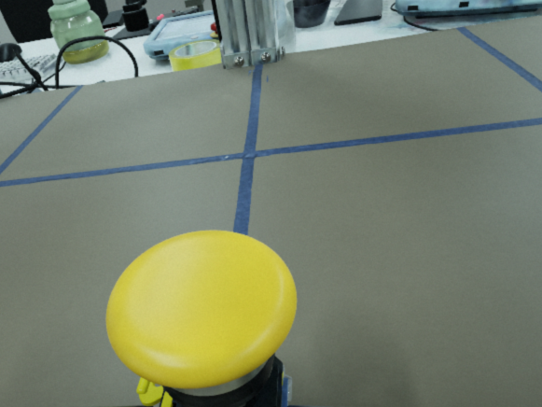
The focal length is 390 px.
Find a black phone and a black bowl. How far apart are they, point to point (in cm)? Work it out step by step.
Black phone: pixel (352, 13), depth ≈ 83.9 cm
Black bowl: pixel (317, 12), depth ≈ 81.7 cm
Gap in the image plane ≈ 7.9 cm
Depth gap = 83.9 - 81.7 = 2.2 cm
Straight-line distance = √(gap in the image plane² + depth gap²) = √(7.9² + 2.2²) = 8.2 cm
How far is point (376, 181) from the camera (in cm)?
26.5
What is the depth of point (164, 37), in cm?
82.2
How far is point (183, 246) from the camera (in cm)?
8.5
